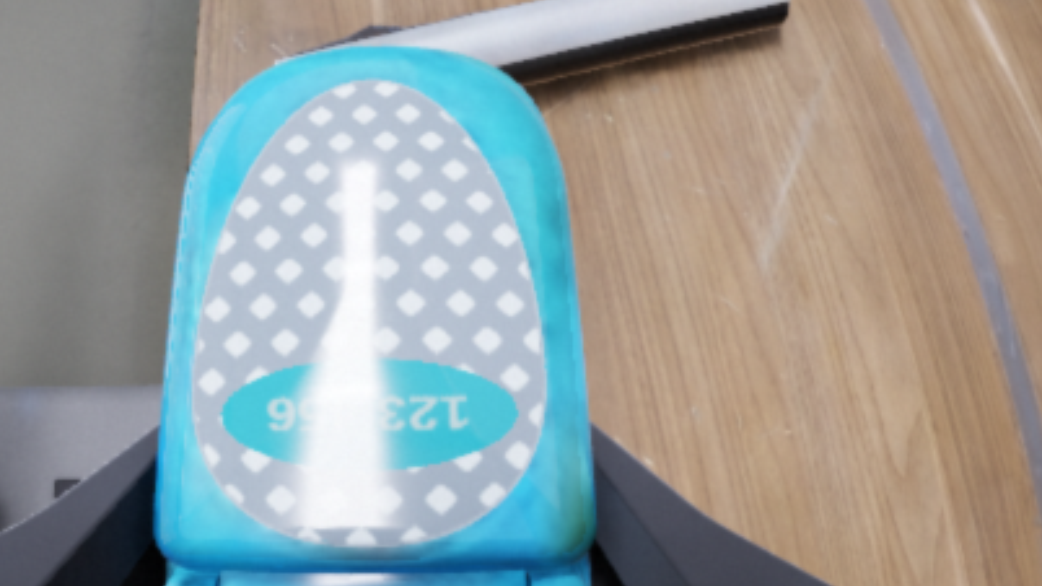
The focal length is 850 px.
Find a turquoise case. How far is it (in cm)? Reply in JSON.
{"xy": [322, 509], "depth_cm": 8.6}
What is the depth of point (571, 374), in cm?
9.5
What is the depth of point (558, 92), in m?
0.488
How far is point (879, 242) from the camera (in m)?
0.442
